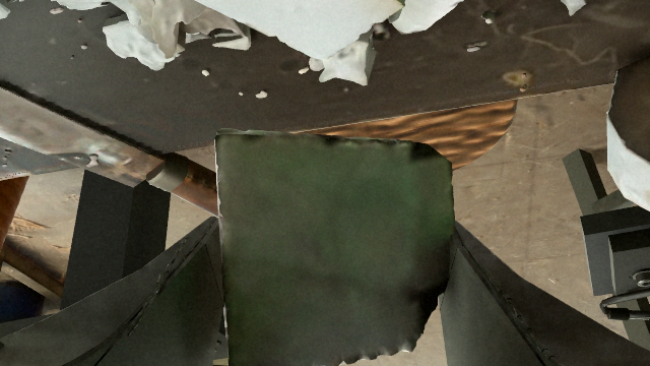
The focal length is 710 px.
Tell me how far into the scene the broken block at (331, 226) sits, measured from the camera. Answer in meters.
0.130 m
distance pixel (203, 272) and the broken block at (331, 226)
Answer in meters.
0.025 m
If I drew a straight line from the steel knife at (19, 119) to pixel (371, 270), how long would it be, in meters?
0.207 m
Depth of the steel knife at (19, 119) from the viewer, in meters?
0.286 m
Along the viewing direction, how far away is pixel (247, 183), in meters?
0.127 m
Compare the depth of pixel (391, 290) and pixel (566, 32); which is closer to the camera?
Pixel (391, 290)
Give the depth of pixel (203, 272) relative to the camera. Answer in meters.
0.129 m
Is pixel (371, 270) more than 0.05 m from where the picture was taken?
Yep
